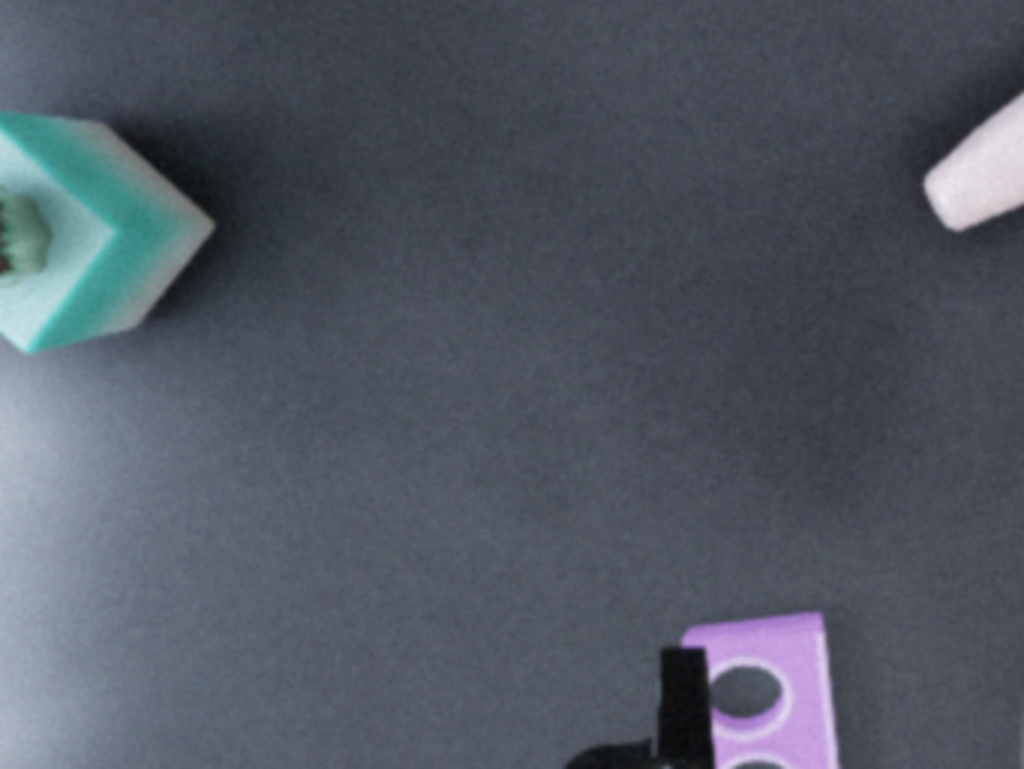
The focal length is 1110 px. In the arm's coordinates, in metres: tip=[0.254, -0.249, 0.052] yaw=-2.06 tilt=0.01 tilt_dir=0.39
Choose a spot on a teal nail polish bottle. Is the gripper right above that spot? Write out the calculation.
Teal nail polish bottle: at (94, 205)
Spot straight below the gripper: (822, 582)
Gap right in the image: about -0.117 m
Gap up in the image: about 0.075 m
Image right, in the arm's axes = (cos(yaw), sin(yaw)) = (cos(-2.06), sin(-2.06)) = (-0.470, -0.883)
Image up, in the arm's axes = (-sin(yaw), cos(yaw)) = (0.883, -0.470)
Move = gap right * image right + gap up * image up = -0.117 * (-0.470, -0.883) + 0.075 * (0.883, -0.470) = (0.121, 0.068) m
New position = tip + move = (0.254, -0.249) + (0.121, 0.068) = (0.375, -0.181) m
Length of the move = sqrt(0.121^2 + 0.068^2) = 0.139 m
Lined up (within 0.02 m)? 0.139 >= 0.02, so no
